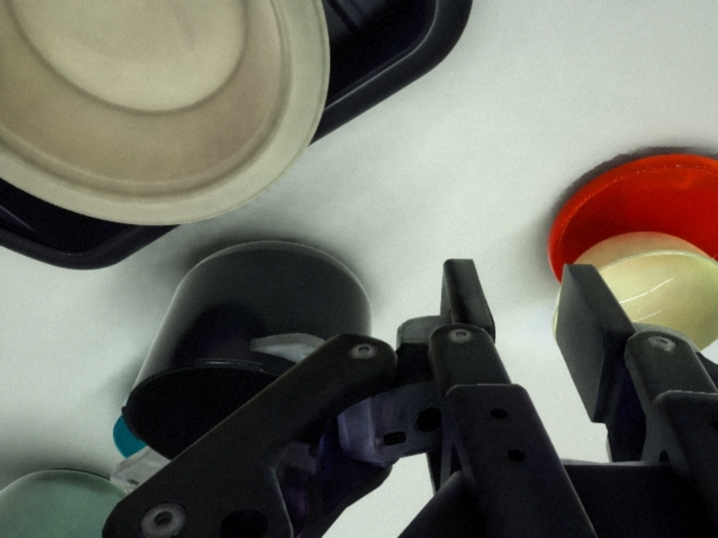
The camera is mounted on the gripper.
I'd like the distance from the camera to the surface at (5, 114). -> ~10.4 in
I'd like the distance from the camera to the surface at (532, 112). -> ~11.2 in
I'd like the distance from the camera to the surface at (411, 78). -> ~9.6 in
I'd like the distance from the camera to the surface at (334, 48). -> ~10.4 in
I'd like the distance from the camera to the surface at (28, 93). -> ~10.6 in
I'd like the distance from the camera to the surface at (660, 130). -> ~11.3 in
